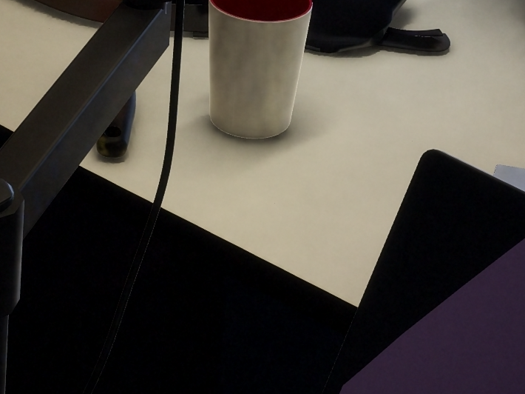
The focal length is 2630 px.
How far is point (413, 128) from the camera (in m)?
2.180
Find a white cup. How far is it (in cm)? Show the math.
Pixel: (251, 57)
Endpoints: (209, 58), (302, 58)
Apparent size = 302 − 209 = 93 px
Actual size ≈ 7.5 cm
Depth = focal length × actual size ÷ apparent size = 2630 × 7.5 ÷ 93 = 212.1 cm
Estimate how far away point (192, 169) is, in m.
2.083
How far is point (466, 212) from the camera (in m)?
1.033
